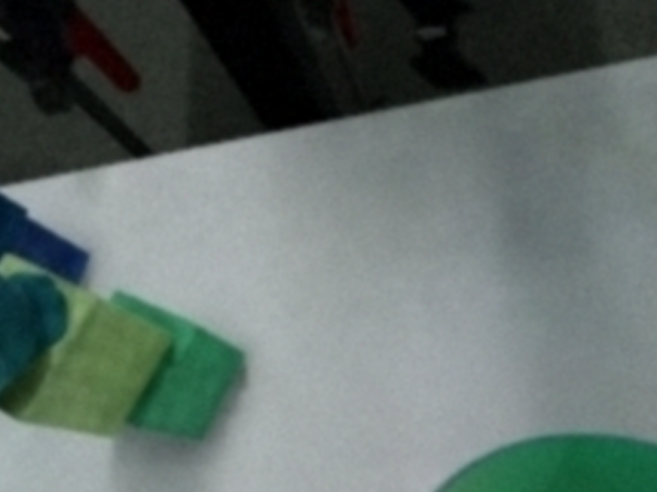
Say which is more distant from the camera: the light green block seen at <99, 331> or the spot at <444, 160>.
The spot at <444, 160> is the farther one.
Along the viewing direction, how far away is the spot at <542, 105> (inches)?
Looks like 12.9 inches.
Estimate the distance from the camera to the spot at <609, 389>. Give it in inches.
Roughly 9.7 inches.
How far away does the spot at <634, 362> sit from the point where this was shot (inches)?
9.8 inches from the camera.
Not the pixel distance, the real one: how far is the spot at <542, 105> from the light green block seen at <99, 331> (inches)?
It's about 10.4 inches.
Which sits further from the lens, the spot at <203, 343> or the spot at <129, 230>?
The spot at <129, 230> lies farther out.
